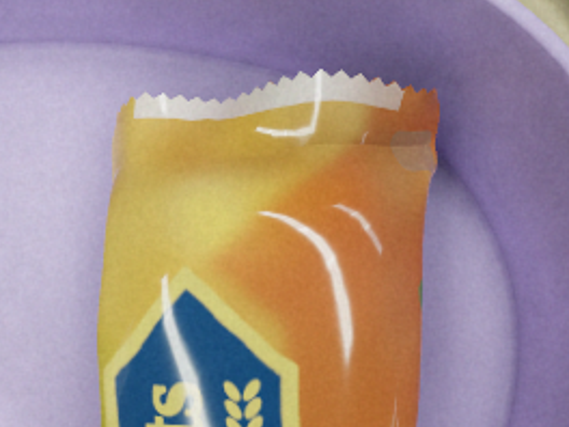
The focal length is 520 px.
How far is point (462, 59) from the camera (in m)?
0.062
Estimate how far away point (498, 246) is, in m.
0.081
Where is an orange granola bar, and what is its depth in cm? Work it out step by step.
Position in the image: (223, 216)
Edges: (99, 403), (417, 423)
Span in the image = sqrt((417 - 99)^2 + (423 - 403)^2) = 319 px
Physical span: about 3.8 cm
Depth = focal length * physical span / span in the image = 520 * 3.8 / 319 = 6.2 cm
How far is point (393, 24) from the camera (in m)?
0.062
